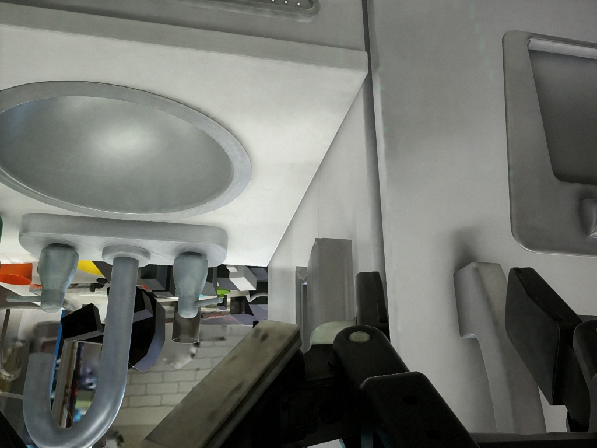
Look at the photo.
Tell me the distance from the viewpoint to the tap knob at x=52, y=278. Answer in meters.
The camera is 0.411 meters from the tap knob at x=52, y=278.

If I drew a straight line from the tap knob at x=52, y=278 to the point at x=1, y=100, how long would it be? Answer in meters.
Estimated: 0.171 meters.

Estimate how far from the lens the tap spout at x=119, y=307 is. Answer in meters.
It's roughly 0.416 meters from the lens.

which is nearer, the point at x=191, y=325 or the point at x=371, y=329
I'd say the point at x=371, y=329.

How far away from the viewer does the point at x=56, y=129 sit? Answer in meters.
It's roughly 0.378 meters from the lens.

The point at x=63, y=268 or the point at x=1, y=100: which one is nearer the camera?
The point at x=1, y=100 is nearer.

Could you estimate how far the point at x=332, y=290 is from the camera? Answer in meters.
It's 0.258 meters away.

